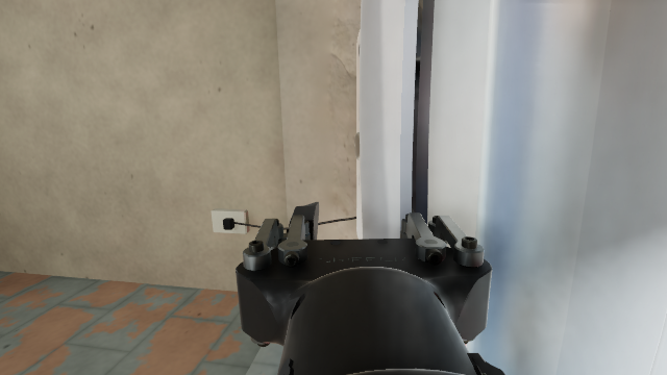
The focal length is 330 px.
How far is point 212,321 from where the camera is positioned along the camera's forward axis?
3.116 ft

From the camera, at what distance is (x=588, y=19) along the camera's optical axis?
118 millimetres

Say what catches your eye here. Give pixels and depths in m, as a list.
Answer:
- white panel (378, 32): 0.168 m

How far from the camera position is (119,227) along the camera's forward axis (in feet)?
3.71

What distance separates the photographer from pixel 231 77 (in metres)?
0.94

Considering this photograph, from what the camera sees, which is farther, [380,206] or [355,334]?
[380,206]

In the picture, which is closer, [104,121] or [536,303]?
[536,303]

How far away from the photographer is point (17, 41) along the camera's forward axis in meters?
1.04

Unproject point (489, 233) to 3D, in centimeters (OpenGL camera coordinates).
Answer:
(7.3, -2.2, -15.3)

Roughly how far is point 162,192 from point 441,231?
1.10m

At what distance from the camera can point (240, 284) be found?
11.6 cm

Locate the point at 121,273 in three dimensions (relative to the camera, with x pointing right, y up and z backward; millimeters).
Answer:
(-761, -308, -1177)

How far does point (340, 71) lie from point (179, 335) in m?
0.83

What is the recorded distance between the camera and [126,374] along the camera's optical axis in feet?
2.50

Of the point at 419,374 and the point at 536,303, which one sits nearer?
the point at 419,374

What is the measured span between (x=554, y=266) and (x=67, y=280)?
153.5cm

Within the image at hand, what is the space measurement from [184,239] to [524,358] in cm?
111.2

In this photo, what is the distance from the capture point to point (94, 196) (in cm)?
112.1
